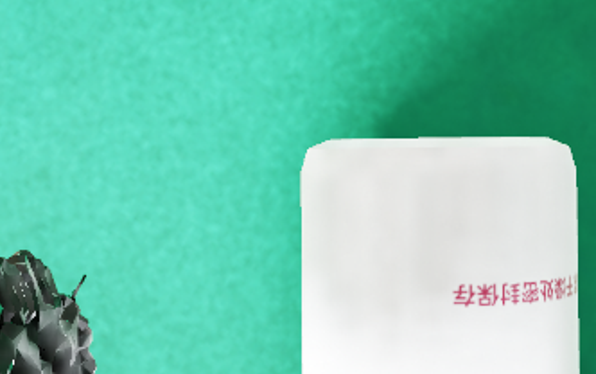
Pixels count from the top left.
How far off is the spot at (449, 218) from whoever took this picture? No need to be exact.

~11 centimeters

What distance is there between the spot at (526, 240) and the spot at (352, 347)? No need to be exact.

~2 centimeters

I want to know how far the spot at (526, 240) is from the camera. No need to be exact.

~11 centimeters

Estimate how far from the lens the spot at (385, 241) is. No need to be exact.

~11 centimeters

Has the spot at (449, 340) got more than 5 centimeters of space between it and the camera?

yes

